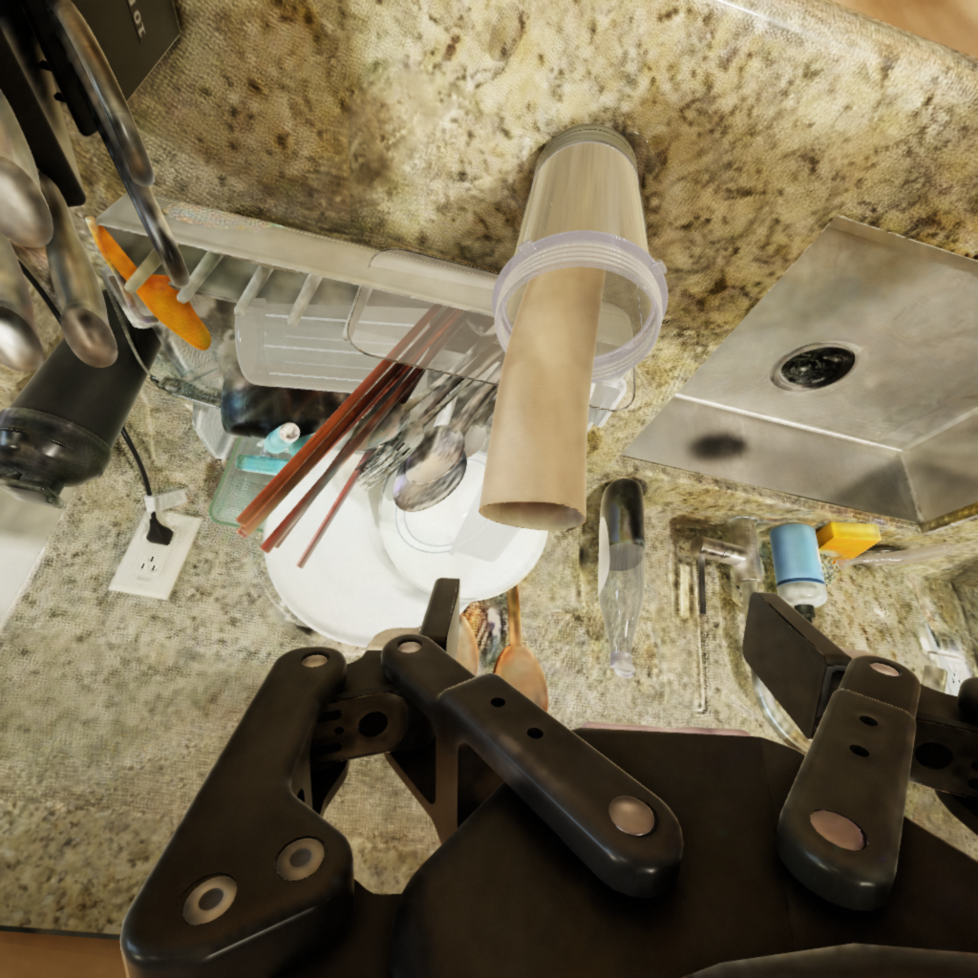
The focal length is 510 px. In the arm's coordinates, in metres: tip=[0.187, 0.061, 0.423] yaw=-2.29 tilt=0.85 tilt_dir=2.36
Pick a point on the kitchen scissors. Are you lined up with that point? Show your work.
Kitchen scissors: pixel (125, 147)
Spot straight below the gripper: (608, 73)
Offset right in the picture ≈ -0.184 m
Offset up in the picture ≈ 0.058 m (as if seen from straight overhead; perspective puts the point's pixel below the landing spot)
Picture right, in the arm's axes = (cos(yaw), sin(yaw)) = (cos(-2.29), sin(-2.29)) = (-0.659, -0.752)
Picture up, in the arm's axes = (-sin(yaw), cos(yaw)) = (0.752, -0.659)
Move = offset right × picture right + offset up × picture up = -0.184 × (-0.659, -0.752) + 0.058 × (0.752, -0.659) = (0.165, 0.100) m
Target = tip + move = (0.187, 0.061) + (0.165, 0.100) = (0.352, 0.161) m
Length of the move = √(0.165² + 0.100²) = 0.193 m
Lined up (within 0.02 m)? 0.193 ≥ 0.02, so no
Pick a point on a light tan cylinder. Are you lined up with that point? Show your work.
Light tan cylinder: pixel (541, 393)
Spot straight below the gripper: (608, 73)
Offset right in the picture ≈ -0.023 m
Offset up in the picture ≈ -0.054 m
Picture right, in the arm's axes = (cos(yaw), sin(yaw)) = (cos(-2.29), sin(-2.29)) = (-0.659, -0.752)
Picture up, in the arm's axes = (-sin(yaw), cos(yaw)) = (0.752, -0.659)
Move = offset right × picture right + offset up × picture up = -0.023 × (-0.659, -0.752) + (-0.054) × (0.752, -0.659) = (-0.025, 0.053) m
Target = tip + move = (0.187, 0.061) + (-0.025, 0.053) = (0.162, 0.114) m
Length of the move = √((-0.025)² + 0.053²) = 0.059 m
Lined up (within 0.02 m)? 0.059 ≥ 0.02, so no
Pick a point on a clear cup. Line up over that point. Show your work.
Clear cup: pixel (568, 215)
Spot straight below the gripper: (608, 73)
Offset right in the picture ≈ -0.017 m
Offset up in the picture ≈ -0.022 m
Picture right, in the arm's axes = (cos(yaw), sin(yaw)) = (cos(-2.29), sin(-2.29)) = (-0.659, -0.752)
Picture up, in the arm's axes = (-sin(yaw), cos(yaw)) = (0.752, -0.659)
Move = offset right × picture right + offset up × picture up = -0.017 × (-0.659, -0.752) + (-0.022) × (0.752, -0.659) = (-0.005, 0.027) m
Target = tip + move = (0.187, 0.061) + (-0.005, 0.027) = (0.182, 0.088) m
Length of the move = √((-0.005)² + 0.027²) = 0.027 m
Already lined up (within 0.02 m)? 0.027 ≥ 0.02, so no
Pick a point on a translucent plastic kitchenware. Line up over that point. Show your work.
Translucent plastic kitchenware: pixel (373, 330)
Spot straight below the gripper: (608, 73)
Offset right in the picture ≈ -0.143 m
Offset up in the picture ≈ -0.104 m
Picture right, in the arm's axes = (cos(yaw), sin(yaw)) = (cos(-2.29), sin(-2.29)) = (-0.659, -0.752)
Picture up, in the arm's axes = (-sin(yaw), cos(yaw)) = (0.752, -0.659)
Move = offset right × picture right + offset up × picture up = -0.143 × (-0.659, -0.752) + (-0.104) × (0.752, -0.659) = (0.016, 0.176) m
Target = tip + move = (0.187, 0.061) + (0.016, 0.176) = (0.203, 0.237) m
Length of the move = √(0.016² + 0.176²) = 0.177 m
Already lined up (within 0.02 m)? 0.177 ≥ 0.02, so no
